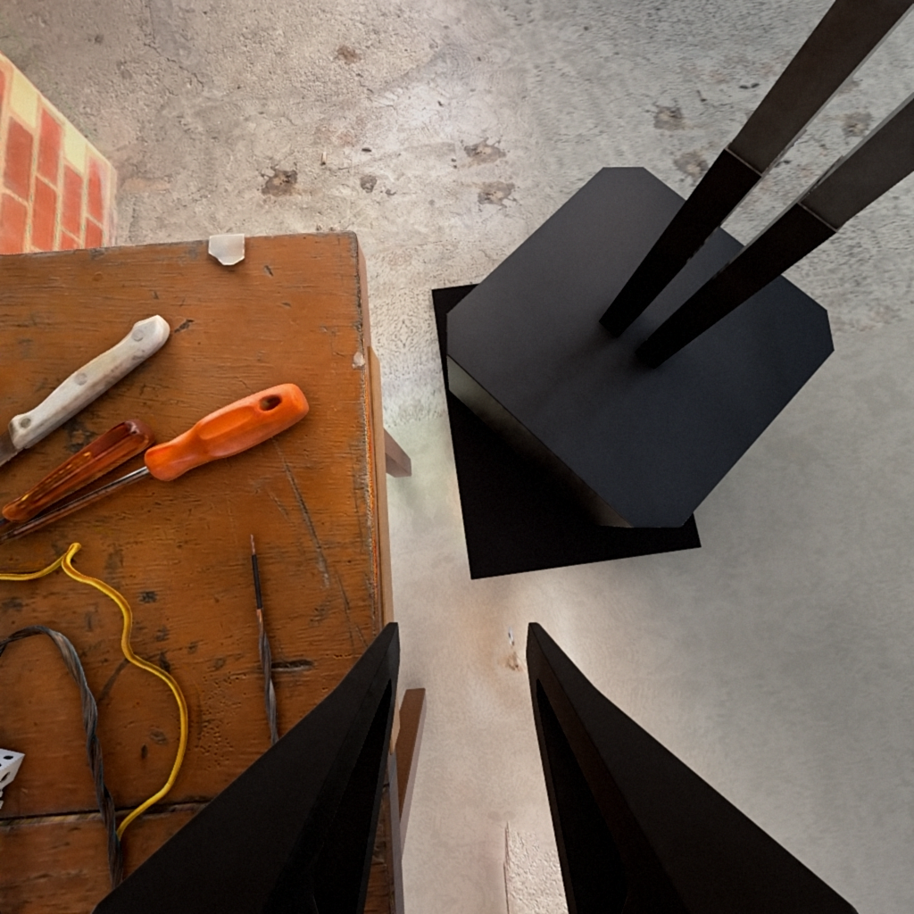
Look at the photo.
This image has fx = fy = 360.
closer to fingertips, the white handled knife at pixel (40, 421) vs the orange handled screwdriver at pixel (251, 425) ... the orange handled screwdriver
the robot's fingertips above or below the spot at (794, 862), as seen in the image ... above
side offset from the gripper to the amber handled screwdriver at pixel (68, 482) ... left: 9 in
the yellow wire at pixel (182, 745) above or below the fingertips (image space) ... below
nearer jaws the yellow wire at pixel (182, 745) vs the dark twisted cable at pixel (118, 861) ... the yellow wire
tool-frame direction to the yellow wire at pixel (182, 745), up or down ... down
